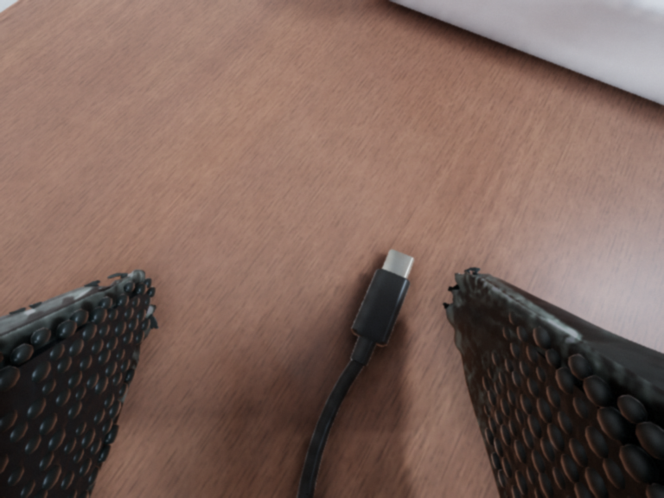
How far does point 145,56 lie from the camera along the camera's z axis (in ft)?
0.478

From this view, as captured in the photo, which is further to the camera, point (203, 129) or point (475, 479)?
point (203, 129)

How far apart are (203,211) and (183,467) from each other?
0.253ft

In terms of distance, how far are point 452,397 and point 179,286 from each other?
8.9 cm

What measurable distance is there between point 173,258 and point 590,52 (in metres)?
0.172

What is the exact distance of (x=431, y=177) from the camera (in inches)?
4.76

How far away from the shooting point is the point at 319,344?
0.100 m

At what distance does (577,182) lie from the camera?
4.69 inches

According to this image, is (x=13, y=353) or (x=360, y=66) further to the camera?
(x=360, y=66)

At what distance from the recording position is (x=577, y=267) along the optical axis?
4.24 inches

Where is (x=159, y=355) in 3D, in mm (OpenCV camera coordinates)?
(-51, 32, 99)

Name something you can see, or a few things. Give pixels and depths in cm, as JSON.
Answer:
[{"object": "black charger cable", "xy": [317, 436], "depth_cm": 8.8}, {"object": "black cable connector", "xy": [383, 284], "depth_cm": 10.0}]

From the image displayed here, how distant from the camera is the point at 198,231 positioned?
0.114 m

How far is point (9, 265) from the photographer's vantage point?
0.111m

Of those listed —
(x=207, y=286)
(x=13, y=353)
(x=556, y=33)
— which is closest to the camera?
(x=13, y=353)

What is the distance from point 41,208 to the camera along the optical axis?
118 mm

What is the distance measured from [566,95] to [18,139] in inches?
8.56

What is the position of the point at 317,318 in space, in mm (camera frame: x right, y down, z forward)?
(-4, 21, 103)
